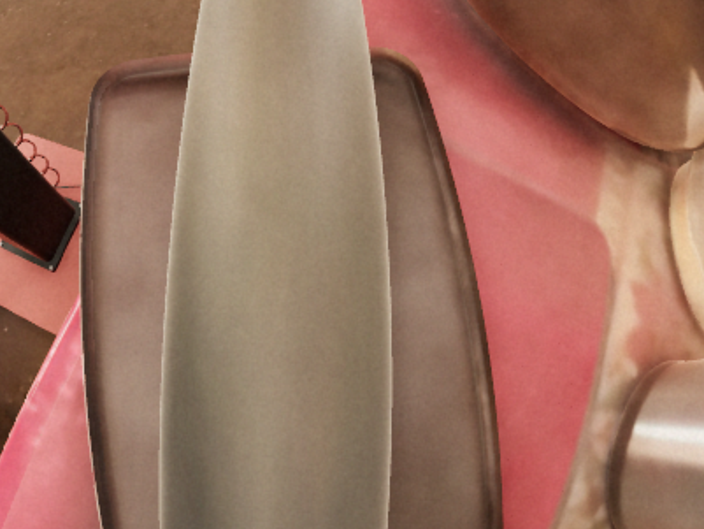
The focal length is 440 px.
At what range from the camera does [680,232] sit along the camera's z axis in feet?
0.95

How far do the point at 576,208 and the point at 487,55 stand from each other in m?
0.13

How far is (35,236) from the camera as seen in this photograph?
0.79 m

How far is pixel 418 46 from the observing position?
28.6 centimetres

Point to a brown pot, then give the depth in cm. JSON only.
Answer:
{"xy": [690, 71], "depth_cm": 20.9}

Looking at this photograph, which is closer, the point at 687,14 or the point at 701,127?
the point at 687,14

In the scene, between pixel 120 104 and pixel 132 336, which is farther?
pixel 120 104

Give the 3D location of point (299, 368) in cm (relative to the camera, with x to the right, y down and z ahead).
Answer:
(-1.3, 2.7, 11.2)

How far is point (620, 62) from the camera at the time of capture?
0.23 m

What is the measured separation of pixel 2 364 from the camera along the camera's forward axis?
843 mm

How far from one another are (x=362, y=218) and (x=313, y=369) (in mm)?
49

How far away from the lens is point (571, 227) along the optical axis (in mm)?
276

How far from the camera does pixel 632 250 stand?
0.29 meters

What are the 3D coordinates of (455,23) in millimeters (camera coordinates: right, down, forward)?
(88, -184, 302)

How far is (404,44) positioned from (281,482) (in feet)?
0.93

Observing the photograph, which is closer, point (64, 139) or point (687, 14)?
point (687, 14)

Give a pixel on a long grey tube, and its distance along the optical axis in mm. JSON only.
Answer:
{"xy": [264, 468], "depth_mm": 103}

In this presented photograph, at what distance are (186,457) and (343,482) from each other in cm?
4.4

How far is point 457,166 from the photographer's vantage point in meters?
0.27
